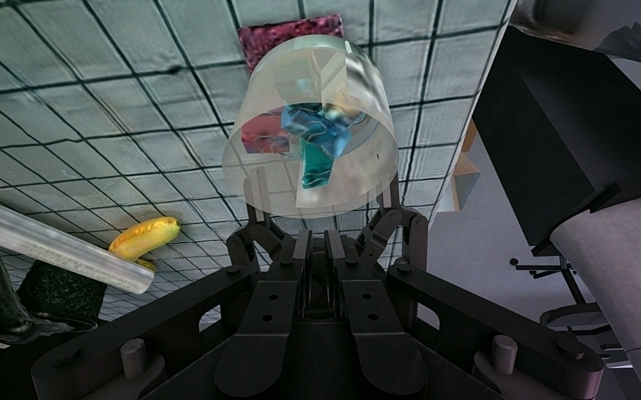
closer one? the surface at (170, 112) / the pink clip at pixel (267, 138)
the pink clip at pixel (267, 138)
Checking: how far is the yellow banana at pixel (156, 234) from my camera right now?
12.9 inches
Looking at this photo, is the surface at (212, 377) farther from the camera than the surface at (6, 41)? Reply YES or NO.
NO
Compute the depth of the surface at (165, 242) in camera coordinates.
13.5 inches
